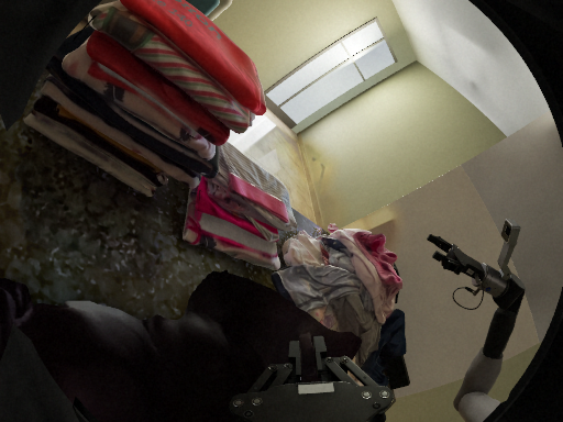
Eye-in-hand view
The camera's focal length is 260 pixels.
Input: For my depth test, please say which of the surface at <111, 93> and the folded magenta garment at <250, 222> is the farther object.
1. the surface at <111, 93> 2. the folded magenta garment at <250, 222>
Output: 2
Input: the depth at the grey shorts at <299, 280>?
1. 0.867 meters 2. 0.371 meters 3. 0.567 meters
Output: 3
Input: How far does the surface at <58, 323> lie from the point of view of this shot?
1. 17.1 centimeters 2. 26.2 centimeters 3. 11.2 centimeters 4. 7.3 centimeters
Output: 1
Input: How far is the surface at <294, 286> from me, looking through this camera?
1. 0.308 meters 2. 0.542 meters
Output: 2
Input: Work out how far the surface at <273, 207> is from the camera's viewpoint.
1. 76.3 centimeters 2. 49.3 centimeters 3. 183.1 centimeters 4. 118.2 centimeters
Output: 2
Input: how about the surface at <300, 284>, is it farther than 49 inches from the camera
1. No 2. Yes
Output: 1
